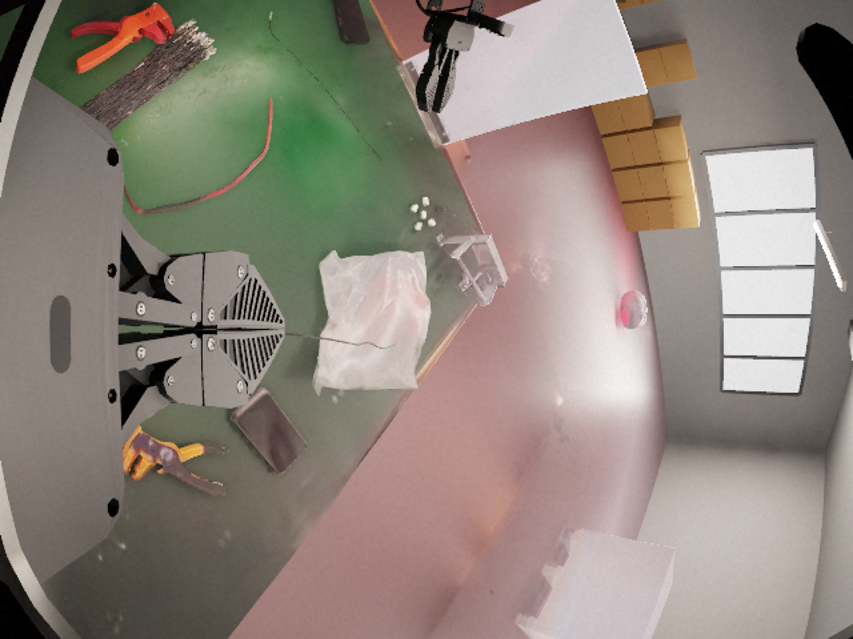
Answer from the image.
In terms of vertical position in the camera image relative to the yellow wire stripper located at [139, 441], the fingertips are further up.
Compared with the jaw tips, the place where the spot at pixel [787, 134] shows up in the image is higher.
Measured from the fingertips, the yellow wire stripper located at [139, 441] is 448 mm away.
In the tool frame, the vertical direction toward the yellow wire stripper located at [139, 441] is down.
